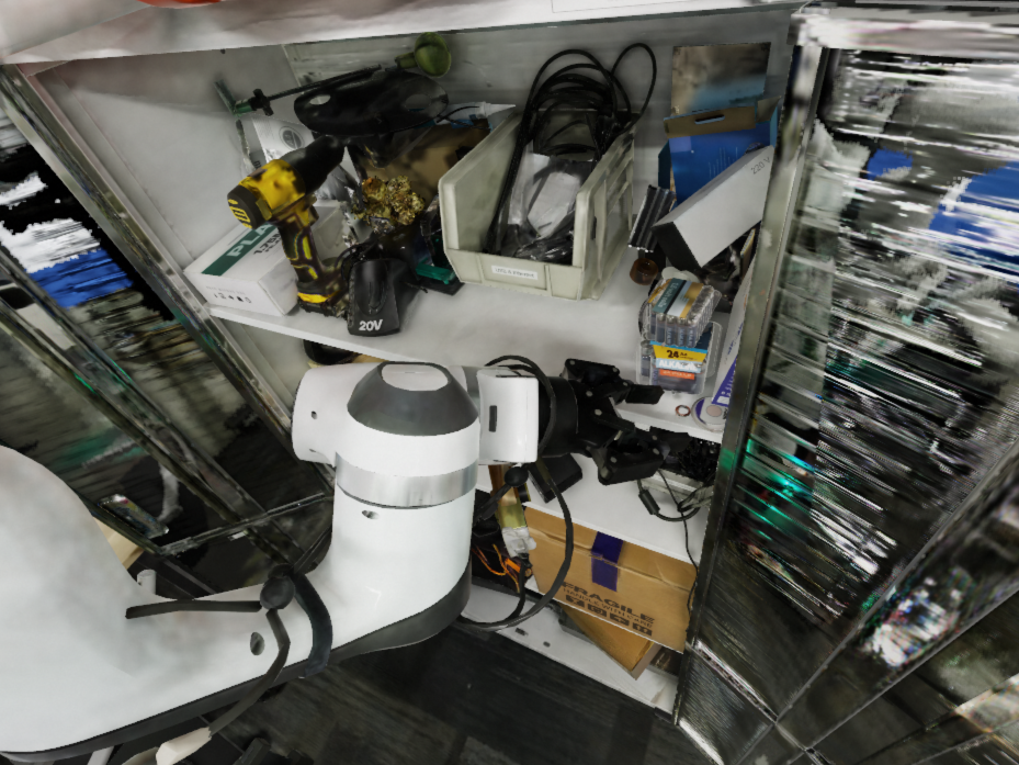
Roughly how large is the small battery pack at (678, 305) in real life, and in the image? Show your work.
Physical span ≈ 7.7 cm
Opposite edges: (660, 343), (691, 281)
Apparent span = √((691 − 660)² + (343 − 281)²) = 69 px
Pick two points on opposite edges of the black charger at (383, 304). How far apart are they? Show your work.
Physical span ≈ 11.0 cm
Opposite edges: (381, 335), (386, 259)
Apparent span = √((386 − 381)² + (335 − 259)²) = 76 px
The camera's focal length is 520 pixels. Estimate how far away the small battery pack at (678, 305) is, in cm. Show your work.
Depth = focal length × physical span / apparent span = 520 × 7.7 / 69 = 58.0 cm
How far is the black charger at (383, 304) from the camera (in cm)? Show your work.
Depth = focal length × physical span / apparent span = 520 × 11.0 / 76 = 75.3 cm
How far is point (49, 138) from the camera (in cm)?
64.5
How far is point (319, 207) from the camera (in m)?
0.881
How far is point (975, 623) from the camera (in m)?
0.390
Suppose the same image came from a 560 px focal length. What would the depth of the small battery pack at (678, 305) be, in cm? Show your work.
Depth = focal length × physical span / apparent span = 560 × 7.7 / 69 = 62.5 cm
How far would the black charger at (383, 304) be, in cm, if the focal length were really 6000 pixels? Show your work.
Depth = focal length × physical span / apparent span = 6000 × 11.0 / 76 = 868.4 cm
